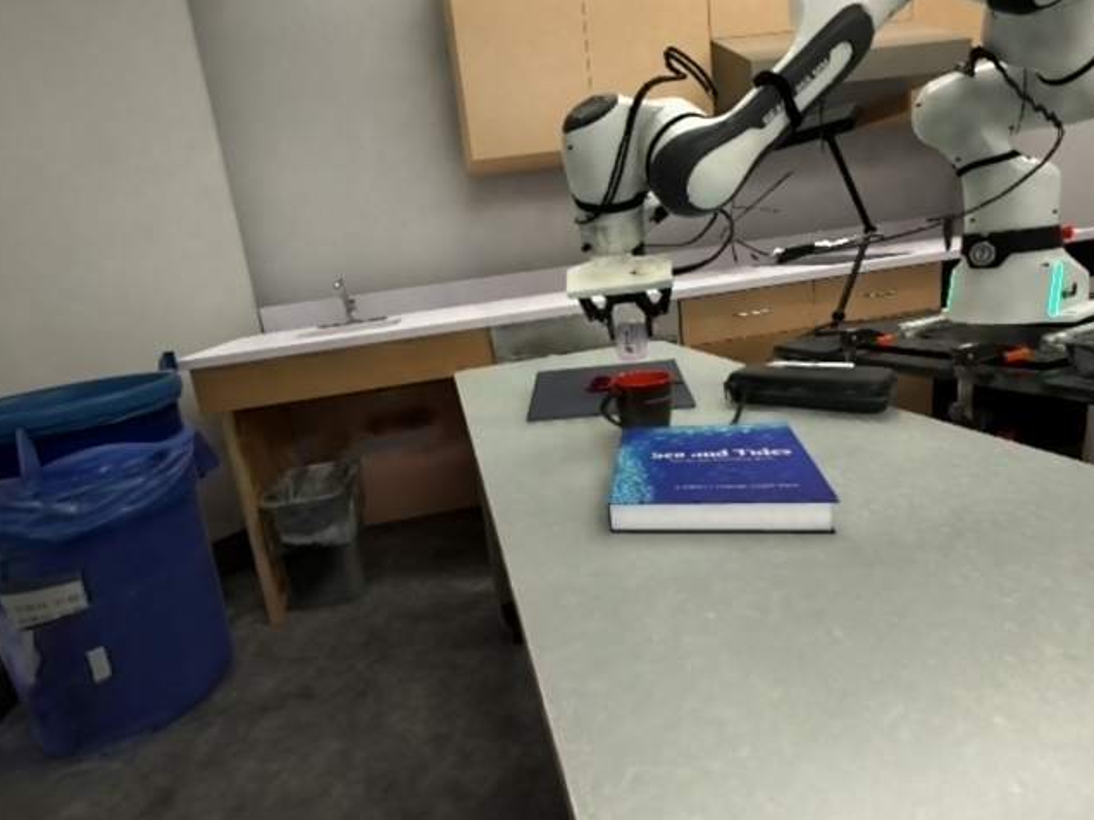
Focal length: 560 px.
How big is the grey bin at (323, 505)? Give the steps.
Actual size ≈ 49.6 cm
Edge pixels: (307, 467), (330, 606)
Size in the image = √((330 − 307)² + (606 − 467)²) = 141 px
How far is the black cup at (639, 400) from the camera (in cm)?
81.6
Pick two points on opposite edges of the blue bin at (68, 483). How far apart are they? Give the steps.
Actual size ≈ 97.4 cm
Edge pixels: (43, 389), (109, 751)
Size in the image = √((109 − 43)² + (751 − 389)²) = 368 px
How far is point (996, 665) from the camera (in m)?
0.349
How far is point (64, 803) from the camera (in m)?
1.252
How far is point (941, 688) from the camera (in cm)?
33.8
